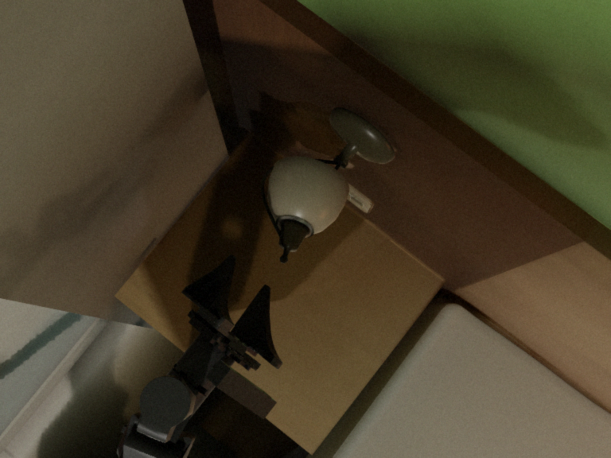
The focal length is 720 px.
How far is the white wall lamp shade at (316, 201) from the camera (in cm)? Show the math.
True size ≈ 11.5 cm
Endpoints: (268, 215), (349, 192)
Size in pixels = √((349 - 268)² + (215 - 192)²) = 84 px
Distance = focal length · true size / size in pixels = 720 · 11.5 / 84 = 98.6 cm
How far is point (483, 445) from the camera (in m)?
1.35
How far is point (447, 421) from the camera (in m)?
1.35
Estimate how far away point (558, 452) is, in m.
1.35
